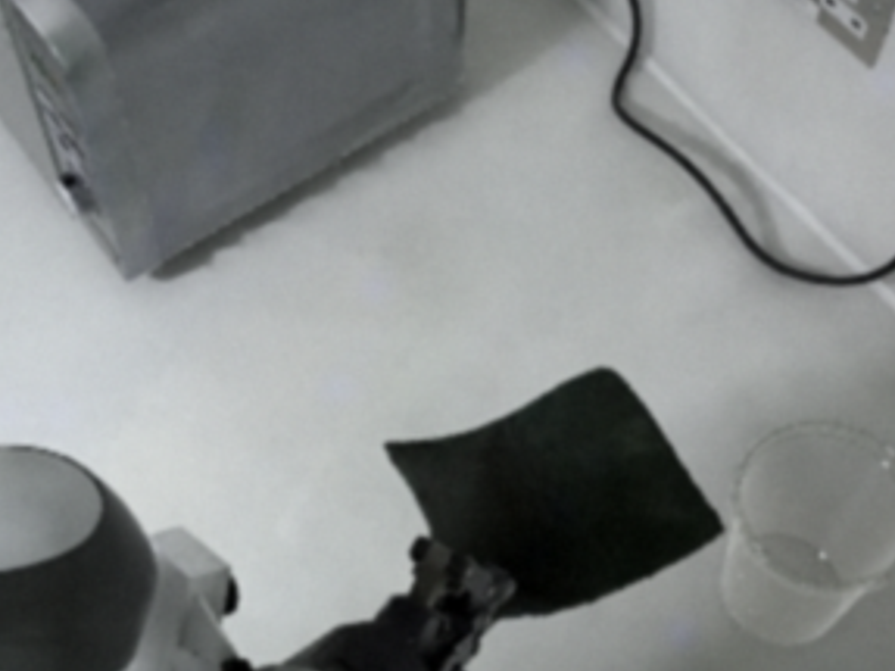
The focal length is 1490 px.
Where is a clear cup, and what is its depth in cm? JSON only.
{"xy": [818, 528], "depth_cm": 92.1}
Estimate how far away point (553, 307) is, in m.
1.036
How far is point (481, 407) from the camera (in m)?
1.001
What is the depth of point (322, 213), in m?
1.087
